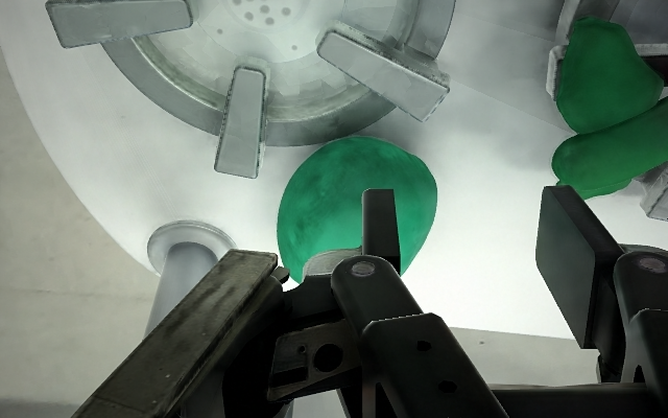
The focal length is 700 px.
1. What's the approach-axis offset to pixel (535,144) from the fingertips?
116 mm
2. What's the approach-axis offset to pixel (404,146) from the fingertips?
119 mm
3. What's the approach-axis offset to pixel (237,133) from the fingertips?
91 mm
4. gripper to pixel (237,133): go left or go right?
Left
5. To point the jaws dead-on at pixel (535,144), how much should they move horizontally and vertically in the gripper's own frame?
49 mm to the right / 22 mm down
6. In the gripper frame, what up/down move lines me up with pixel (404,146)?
24 mm down
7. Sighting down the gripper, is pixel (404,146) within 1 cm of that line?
No
